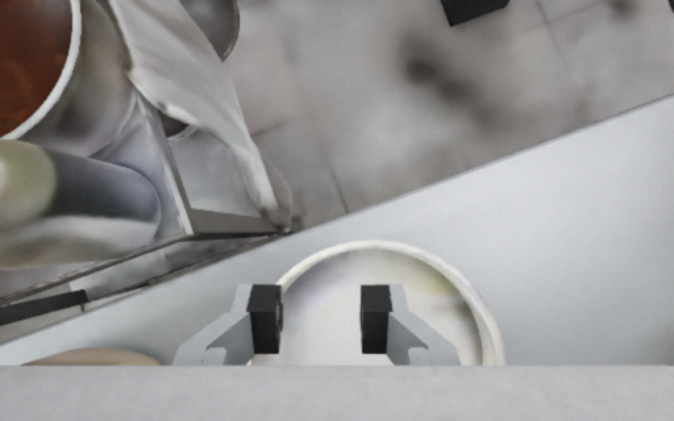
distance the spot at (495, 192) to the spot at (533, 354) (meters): 0.107
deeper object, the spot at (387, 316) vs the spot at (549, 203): spot at (549, 203)
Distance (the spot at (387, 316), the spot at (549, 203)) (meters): 0.208
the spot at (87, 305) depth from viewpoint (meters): 1.179
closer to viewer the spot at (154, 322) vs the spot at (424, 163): spot at (154, 322)
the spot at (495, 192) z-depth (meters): 0.321
